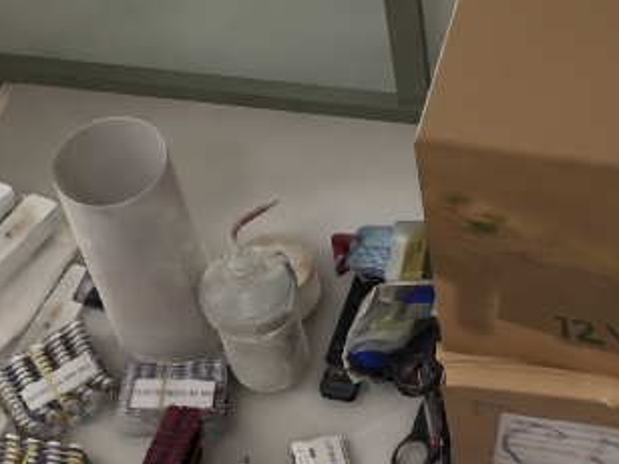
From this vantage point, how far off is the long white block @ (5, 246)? 1.39m.
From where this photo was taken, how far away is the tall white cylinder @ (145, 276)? 1.25m.
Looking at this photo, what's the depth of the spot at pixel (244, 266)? 1.22m.
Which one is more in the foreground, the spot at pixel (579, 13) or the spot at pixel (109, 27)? The spot at pixel (579, 13).
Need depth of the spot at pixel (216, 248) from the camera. 1.43m.
